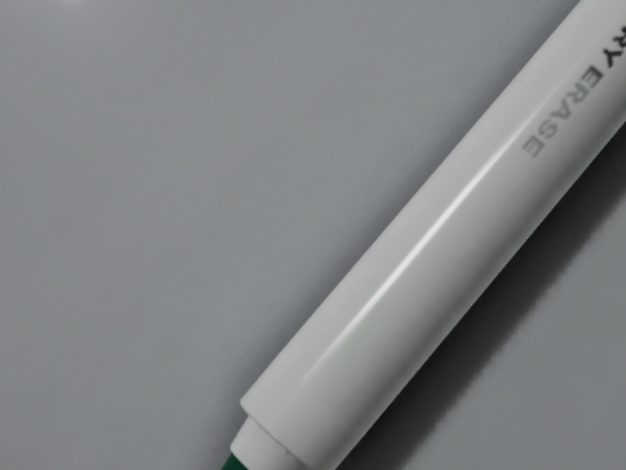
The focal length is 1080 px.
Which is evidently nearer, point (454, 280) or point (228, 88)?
point (454, 280)

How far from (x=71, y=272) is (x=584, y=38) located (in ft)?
0.31

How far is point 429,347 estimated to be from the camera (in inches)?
6.65

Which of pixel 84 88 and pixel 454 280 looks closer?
pixel 454 280

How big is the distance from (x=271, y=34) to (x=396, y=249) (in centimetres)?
5.0

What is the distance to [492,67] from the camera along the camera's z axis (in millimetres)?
188

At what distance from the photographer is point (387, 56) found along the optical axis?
0.623ft

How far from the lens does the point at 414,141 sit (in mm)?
187

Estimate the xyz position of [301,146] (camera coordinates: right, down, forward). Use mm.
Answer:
(-2, -16, 189)

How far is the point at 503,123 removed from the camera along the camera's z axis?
6.69 inches

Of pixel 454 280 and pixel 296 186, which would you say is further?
pixel 296 186

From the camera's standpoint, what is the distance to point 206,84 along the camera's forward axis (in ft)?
0.63

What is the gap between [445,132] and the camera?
18.7 centimetres

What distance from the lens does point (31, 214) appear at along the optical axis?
0.625 feet

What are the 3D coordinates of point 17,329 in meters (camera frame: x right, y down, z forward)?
(-0.051, 0.016, 0.187)

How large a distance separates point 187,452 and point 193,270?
3.1 centimetres
